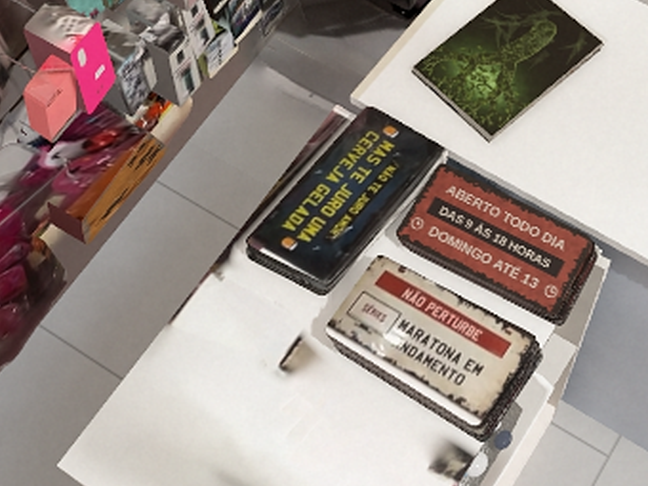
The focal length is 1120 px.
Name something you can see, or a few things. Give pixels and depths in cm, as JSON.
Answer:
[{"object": "dark green plaque", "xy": [462, 69], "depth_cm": 200.4}, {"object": "signs", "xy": [530, 357], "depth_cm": 177.5}]

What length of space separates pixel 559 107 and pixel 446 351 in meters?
0.508

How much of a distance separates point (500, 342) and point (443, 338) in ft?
0.301

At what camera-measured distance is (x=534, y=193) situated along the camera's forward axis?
190.1 cm

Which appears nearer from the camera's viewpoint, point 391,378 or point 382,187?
point 391,378

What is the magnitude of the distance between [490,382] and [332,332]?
0.872ft

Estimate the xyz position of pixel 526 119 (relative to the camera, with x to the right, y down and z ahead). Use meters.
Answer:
(0.362, -0.220, 1.963)

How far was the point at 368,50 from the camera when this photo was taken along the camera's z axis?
3.236 meters

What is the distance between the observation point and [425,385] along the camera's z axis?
175.8 cm

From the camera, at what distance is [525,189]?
75.04 inches

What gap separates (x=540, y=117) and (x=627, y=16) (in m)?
0.278

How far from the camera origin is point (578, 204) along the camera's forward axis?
1885mm

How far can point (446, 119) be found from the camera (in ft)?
6.486

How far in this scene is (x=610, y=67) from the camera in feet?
6.535

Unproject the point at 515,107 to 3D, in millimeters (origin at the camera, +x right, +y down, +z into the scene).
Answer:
(341, -241, 1961)

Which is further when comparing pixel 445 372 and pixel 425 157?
pixel 425 157

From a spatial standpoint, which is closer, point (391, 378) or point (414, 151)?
point (391, 378)

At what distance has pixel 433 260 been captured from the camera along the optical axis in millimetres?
1876
